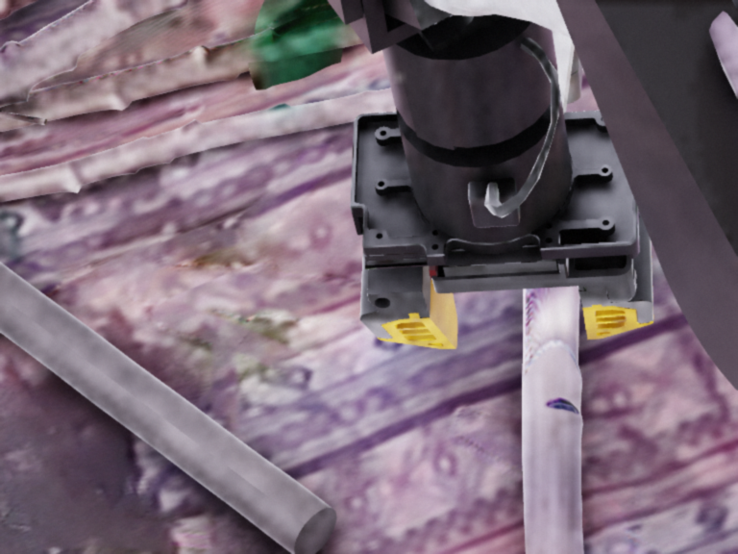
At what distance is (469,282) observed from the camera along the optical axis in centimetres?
102.8

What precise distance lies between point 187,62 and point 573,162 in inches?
10.14

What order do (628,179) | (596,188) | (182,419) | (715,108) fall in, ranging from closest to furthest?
(715,108), (628,179), (596,188), (182,419)

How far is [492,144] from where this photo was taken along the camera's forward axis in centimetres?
98.5

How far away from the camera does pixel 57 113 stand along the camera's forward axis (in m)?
1.24

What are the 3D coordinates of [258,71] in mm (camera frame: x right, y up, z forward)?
(-47, 88, 1243)

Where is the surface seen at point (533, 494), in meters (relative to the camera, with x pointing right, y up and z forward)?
(0.061, -0.081, 1.082)

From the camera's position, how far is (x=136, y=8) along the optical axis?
1.23 meters

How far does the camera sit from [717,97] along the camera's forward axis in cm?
66.9

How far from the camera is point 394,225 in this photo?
1032 millimetres

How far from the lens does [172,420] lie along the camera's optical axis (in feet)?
3.68

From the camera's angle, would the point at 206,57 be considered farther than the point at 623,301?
Yes

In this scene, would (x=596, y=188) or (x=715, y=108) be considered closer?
(x=715, y=108)

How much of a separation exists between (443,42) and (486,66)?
0.054 ft

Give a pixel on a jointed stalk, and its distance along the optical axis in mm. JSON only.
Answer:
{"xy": [12, 188], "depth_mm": 1217}

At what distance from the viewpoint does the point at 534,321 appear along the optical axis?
1.13 m

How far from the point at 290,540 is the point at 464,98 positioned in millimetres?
218
